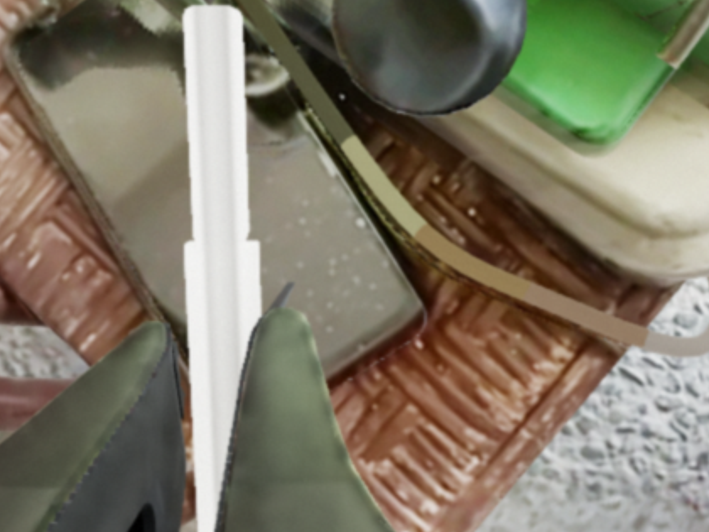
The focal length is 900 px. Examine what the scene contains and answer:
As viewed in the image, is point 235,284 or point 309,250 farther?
point 309,250

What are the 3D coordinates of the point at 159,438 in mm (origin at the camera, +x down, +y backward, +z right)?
(16, -82, -18)

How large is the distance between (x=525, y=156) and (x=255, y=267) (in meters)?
0.17

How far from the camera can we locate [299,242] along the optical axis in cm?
29.1

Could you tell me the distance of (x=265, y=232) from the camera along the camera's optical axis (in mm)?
293

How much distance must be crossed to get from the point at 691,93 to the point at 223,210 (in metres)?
0.18

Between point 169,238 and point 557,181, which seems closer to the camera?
point 557,181

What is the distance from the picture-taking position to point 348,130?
0.960ft

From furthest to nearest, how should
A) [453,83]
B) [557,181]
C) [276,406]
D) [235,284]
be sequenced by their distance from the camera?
[557,181] → [453,83] → [235,284] → [276,406]

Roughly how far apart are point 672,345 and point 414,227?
86mm

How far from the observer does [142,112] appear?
0.996 ft

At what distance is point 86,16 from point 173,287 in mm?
98

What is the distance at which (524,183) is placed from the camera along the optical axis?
261 mm

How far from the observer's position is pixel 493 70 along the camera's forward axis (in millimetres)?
164

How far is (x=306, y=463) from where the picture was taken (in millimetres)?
60

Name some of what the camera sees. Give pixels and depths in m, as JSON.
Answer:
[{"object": "beige cord", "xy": [490, 279], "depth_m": 0.277}]

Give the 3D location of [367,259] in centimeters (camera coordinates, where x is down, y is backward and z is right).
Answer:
(-0.2, -28.6, 0.4)

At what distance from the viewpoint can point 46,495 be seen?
5.8cm
